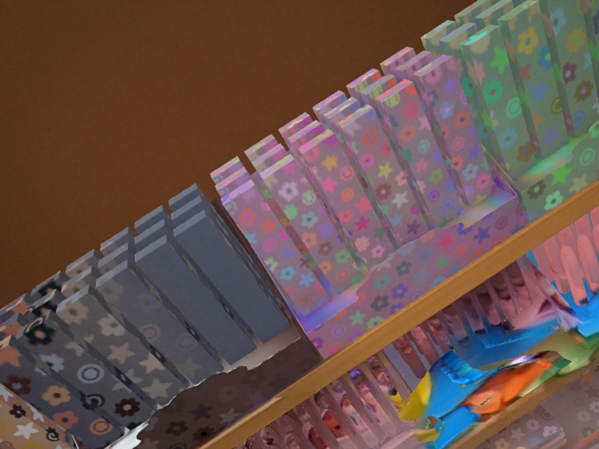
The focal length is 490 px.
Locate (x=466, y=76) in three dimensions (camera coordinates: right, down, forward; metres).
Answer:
(0.143, -0.127, 0.419)

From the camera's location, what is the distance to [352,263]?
1.410ft

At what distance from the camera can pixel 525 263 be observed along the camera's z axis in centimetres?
59.4

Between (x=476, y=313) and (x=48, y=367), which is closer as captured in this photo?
(x=48, y=367)

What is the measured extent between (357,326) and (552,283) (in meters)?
0.310

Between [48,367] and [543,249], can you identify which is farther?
[543,249]

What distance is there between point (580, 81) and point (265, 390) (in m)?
0.386

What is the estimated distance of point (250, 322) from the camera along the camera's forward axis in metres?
0.424

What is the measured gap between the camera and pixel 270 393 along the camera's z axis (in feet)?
1.435

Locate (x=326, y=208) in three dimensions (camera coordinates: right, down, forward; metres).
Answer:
(0.026, -0.015, 0.468)

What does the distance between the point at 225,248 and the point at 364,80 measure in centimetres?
18.9

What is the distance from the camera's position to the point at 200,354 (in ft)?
1.386

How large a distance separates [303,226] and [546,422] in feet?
1.483

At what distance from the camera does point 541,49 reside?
395 mm

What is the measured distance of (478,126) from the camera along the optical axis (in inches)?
17.49

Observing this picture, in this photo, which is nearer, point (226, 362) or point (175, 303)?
point (175, 303)

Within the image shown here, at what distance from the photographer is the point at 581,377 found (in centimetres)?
68.9
